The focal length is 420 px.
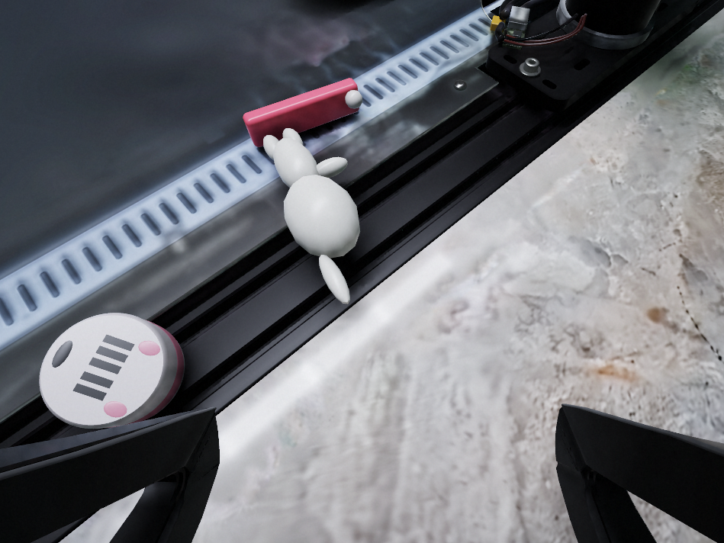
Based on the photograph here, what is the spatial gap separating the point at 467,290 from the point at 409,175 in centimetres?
9.8

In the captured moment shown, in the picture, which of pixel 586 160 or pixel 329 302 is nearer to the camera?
pixel 329 302

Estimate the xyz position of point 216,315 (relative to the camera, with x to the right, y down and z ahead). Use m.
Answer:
(-0.078, 0.024, 0.240)

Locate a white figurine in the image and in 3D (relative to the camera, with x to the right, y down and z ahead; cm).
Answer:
[311, 197], at (-2.3, -3.5, 20.6)

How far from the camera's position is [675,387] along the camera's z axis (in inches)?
7.30

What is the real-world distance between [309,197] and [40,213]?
0.534 ft

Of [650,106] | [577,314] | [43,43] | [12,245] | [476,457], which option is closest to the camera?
[476,457]

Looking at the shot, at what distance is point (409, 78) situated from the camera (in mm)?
297

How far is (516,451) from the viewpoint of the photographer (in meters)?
0.179

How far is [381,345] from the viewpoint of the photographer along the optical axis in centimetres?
20.8

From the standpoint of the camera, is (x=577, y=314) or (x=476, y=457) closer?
(x=476, y=457)

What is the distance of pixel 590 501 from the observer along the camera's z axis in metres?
0.073

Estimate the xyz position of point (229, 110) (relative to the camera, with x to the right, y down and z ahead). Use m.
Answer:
(-0.086, -0.108, 0.291)

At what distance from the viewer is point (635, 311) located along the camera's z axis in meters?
0.205

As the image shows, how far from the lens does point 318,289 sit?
0.234 meters

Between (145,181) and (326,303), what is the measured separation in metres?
0.132

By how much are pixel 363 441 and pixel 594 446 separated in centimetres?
13.2

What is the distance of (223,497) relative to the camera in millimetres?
182
